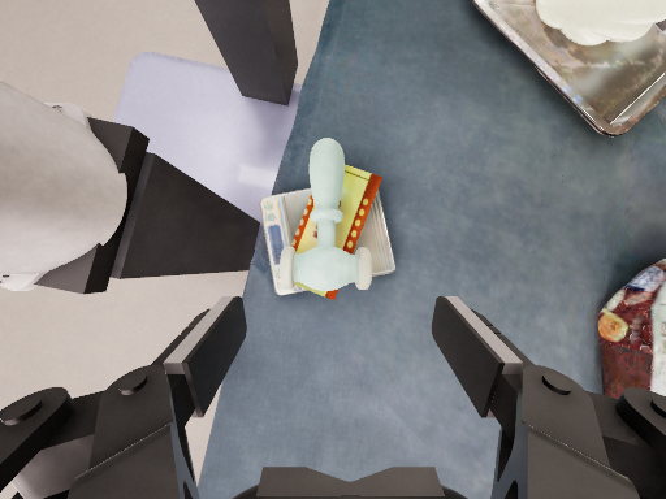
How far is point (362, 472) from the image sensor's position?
220 mm

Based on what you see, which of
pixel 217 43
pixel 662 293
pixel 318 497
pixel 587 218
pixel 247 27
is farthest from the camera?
pixel 217 43

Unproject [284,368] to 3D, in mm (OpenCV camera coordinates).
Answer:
(-50, 123, 225)

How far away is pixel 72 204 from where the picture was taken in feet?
0.596

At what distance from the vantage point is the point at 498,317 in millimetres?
235

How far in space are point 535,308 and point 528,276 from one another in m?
0.036

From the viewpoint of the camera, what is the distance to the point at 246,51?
0.499 m

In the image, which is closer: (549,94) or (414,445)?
(414,445)

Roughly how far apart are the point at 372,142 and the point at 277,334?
0.768 ft

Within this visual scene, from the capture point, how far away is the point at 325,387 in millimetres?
225

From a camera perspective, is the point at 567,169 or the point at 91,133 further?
the point at 567,169

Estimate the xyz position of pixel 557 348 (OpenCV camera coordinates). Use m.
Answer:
(0.242, 0.107, 0.235)

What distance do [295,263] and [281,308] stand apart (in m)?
0.087

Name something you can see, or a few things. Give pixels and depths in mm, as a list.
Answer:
- light green mallet (323, 267): 158 mm

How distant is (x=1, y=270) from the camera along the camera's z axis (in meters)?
0.179

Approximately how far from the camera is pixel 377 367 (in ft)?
0.748

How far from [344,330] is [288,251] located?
116mm

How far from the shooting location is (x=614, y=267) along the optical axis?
0.243m
